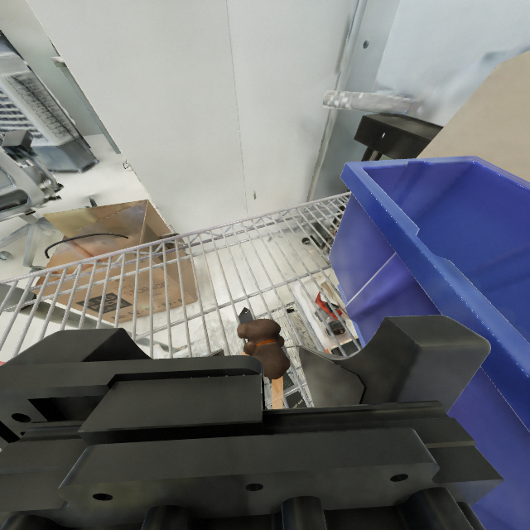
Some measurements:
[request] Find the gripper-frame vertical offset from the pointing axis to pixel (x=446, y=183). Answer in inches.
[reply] It's 5.6 inches up in the gripper's frame.
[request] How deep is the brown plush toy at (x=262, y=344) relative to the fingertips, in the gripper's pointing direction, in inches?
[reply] Roughly 0.7 inches ahead of the tips.
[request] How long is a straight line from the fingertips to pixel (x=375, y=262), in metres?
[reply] It's 0.128 metres.
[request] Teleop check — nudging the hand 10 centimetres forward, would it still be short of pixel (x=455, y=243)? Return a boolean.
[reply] False
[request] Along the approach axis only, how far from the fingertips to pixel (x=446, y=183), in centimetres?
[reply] 7.6 centimetres forward.
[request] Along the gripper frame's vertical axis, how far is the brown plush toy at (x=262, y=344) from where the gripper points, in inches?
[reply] Move the gripper 0.5 inches down.
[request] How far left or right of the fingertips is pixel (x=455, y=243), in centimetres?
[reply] Just about 20.6 centimetres right.
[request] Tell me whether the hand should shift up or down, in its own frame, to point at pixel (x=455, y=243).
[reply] Move up.
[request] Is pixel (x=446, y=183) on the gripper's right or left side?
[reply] That's right.
